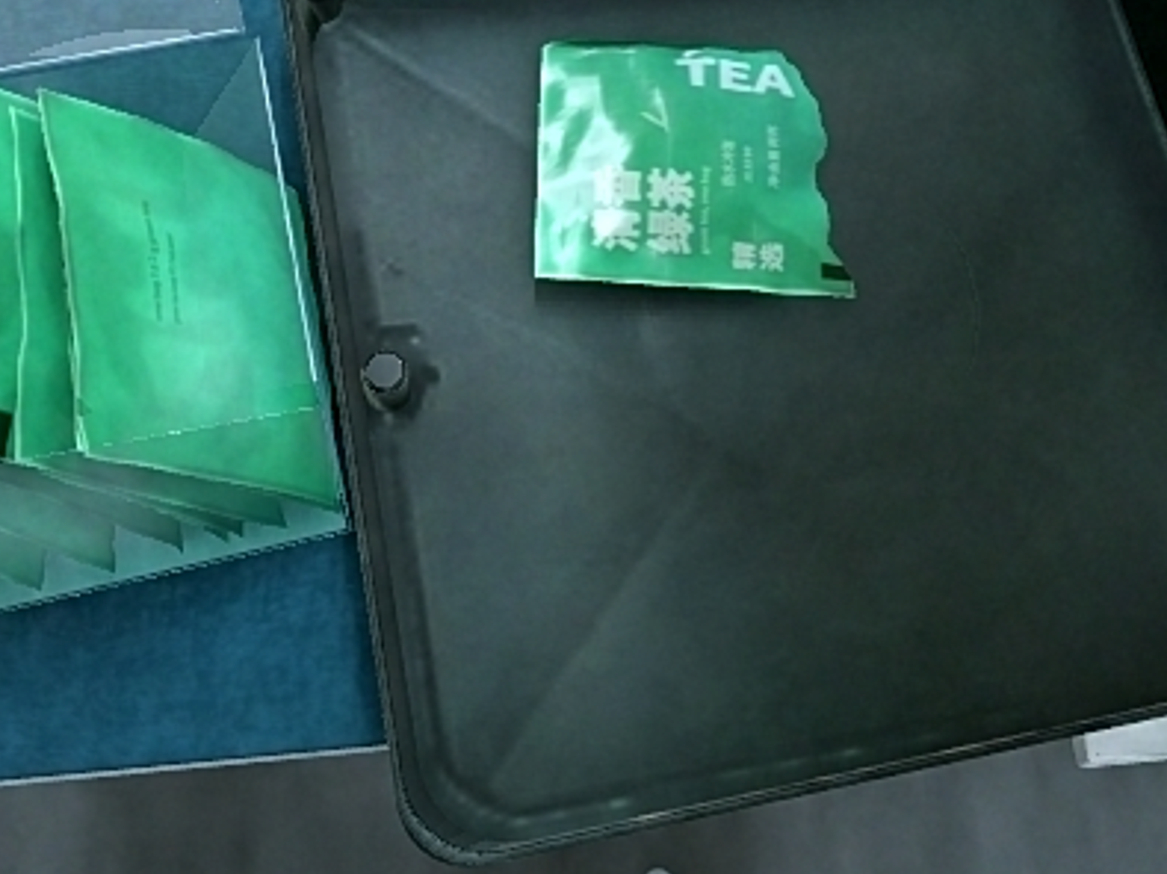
How wide should I open the fingers to get around the green sachet at (669, 143) (centimetres)? Answer in a sentence.
Answer:
My estimate is 8.7cm.
